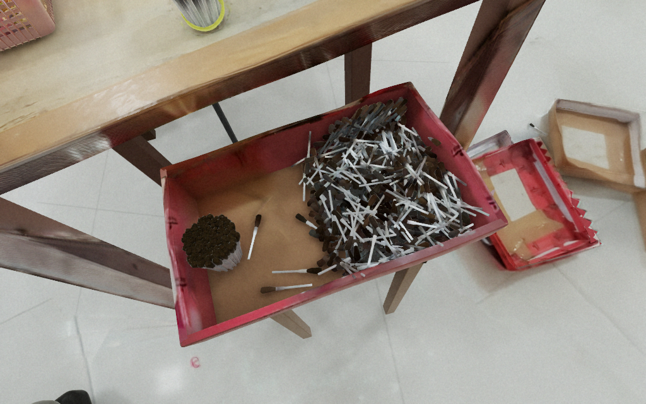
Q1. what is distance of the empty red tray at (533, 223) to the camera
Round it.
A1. 0.92 metres

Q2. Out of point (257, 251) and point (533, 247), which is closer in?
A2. point (257, 251)

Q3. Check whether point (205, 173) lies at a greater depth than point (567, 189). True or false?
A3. false

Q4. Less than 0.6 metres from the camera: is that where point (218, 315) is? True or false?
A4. true

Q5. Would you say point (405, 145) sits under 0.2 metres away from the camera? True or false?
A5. false

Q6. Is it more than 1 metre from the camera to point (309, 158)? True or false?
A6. false

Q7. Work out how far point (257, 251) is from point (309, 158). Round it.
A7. 0.14 metres

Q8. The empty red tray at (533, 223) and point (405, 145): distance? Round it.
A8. 0.70 metres

